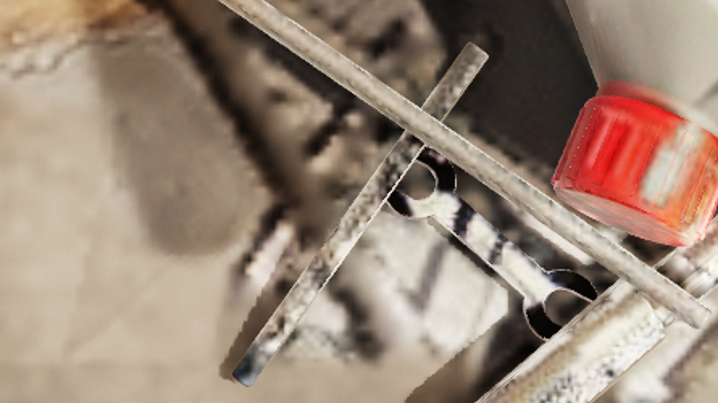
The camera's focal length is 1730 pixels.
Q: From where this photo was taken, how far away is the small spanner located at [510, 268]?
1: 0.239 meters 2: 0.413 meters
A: 2
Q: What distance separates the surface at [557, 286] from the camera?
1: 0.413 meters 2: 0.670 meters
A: 1
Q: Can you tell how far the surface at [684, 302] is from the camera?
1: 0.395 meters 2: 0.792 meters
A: 1
